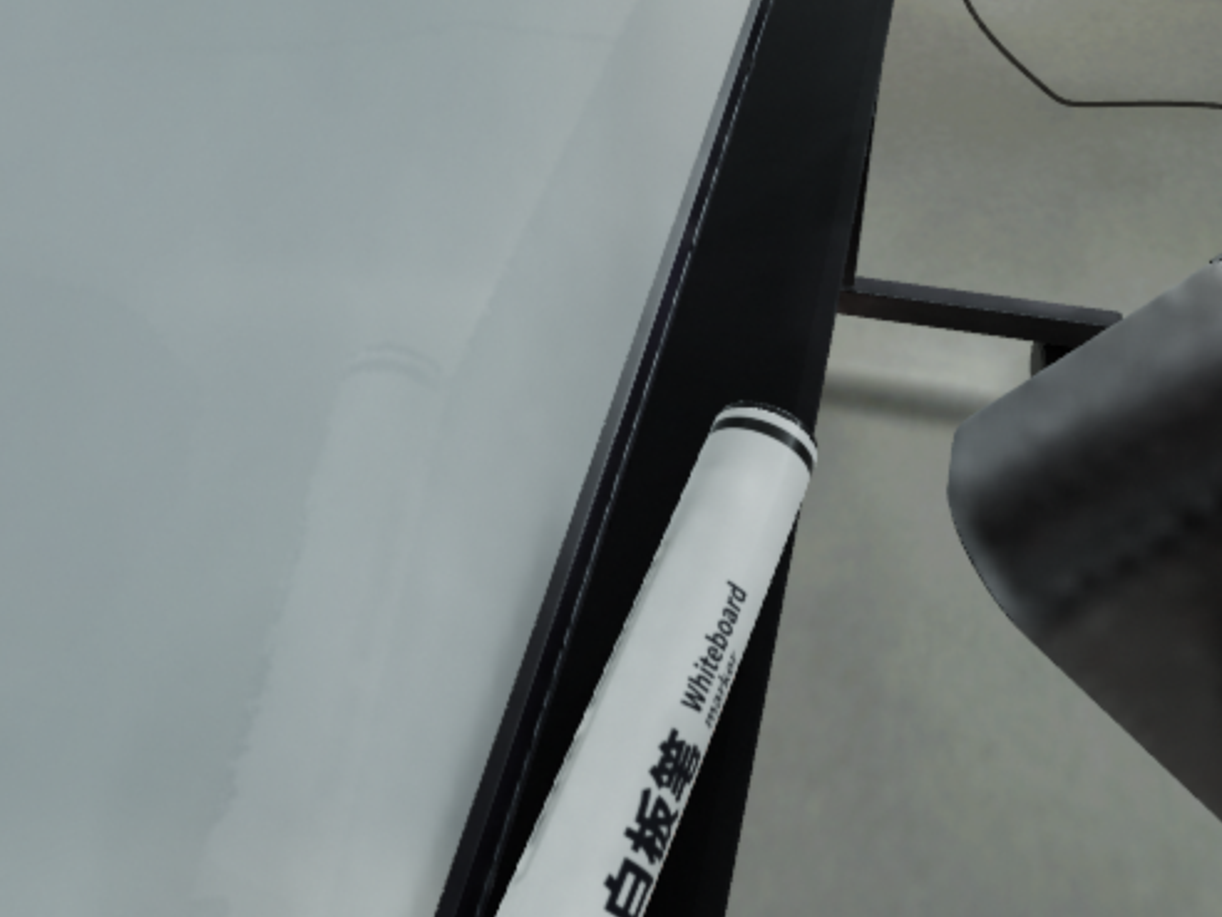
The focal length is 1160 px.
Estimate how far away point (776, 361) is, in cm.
21.7
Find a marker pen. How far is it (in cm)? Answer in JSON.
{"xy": [584, 833], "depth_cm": 12.8}
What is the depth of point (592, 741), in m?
0.14
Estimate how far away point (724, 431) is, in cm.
16.2
